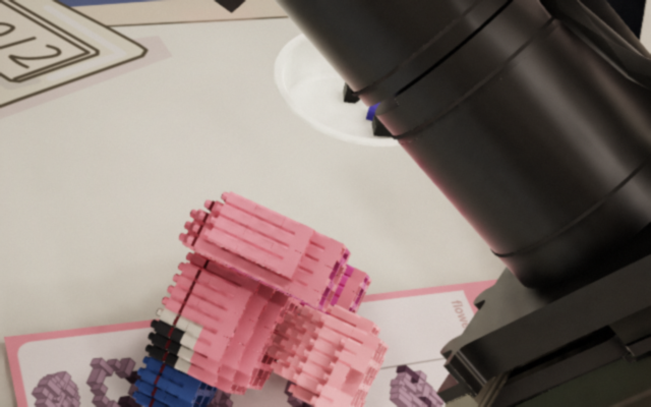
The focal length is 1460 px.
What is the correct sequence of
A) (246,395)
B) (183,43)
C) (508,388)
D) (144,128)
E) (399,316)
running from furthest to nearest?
(183,43) > (144,128) > (399,316) > (246,395) > (508,388)

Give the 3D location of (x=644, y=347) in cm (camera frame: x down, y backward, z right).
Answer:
(3.2, -32.0, 7.0)

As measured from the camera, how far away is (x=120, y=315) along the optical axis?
20.68 inches

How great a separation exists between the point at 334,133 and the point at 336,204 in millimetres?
41

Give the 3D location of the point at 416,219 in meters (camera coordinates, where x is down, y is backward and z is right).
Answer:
(0.006, -0.588, 0.037)

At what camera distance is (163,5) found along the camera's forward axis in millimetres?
657

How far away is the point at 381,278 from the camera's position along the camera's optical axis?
56.2 centimetres

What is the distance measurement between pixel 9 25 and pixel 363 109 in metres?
0.162

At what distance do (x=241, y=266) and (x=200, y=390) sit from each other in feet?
0.195

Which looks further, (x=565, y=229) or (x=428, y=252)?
(x=428, y=252)

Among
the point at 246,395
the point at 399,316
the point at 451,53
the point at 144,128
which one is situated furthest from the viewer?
the point at 144,128

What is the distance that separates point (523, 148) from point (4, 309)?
0.862ft

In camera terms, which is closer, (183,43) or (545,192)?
(545,192)

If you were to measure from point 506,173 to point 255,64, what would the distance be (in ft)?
1.100

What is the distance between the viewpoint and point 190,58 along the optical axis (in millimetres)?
634

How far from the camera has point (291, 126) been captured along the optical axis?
61.5 cm

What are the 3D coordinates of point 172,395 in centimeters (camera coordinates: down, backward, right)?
(6.3, -47.6, -5.0)

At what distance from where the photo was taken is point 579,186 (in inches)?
12.33

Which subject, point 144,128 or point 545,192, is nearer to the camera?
point 545,192

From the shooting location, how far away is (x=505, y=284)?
0.355 m

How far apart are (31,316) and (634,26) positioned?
1.686 ft

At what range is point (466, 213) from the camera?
333 millimetres

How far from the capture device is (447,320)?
21.59 inches
